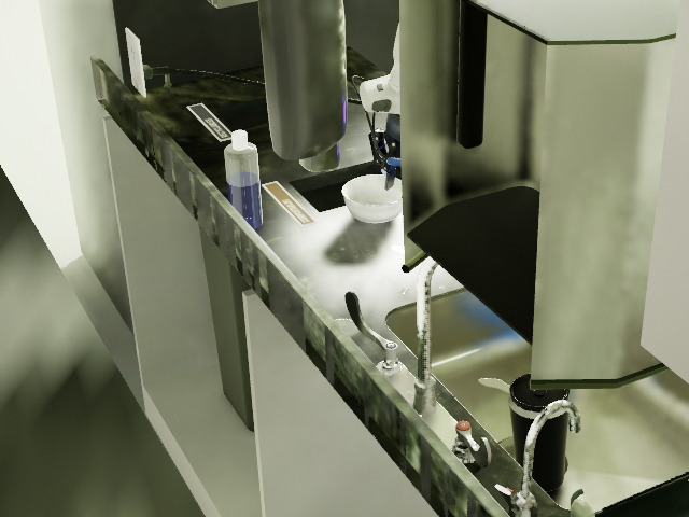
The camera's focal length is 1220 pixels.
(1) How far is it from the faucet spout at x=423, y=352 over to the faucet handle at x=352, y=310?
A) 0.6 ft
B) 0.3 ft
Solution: A
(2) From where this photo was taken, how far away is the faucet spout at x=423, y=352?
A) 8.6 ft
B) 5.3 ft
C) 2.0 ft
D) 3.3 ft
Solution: B
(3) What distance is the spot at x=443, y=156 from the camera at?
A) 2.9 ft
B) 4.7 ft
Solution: B
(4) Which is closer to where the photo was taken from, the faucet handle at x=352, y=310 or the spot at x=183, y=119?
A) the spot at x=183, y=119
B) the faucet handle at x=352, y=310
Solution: B
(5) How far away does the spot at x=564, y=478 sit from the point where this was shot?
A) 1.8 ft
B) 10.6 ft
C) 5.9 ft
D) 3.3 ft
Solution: C
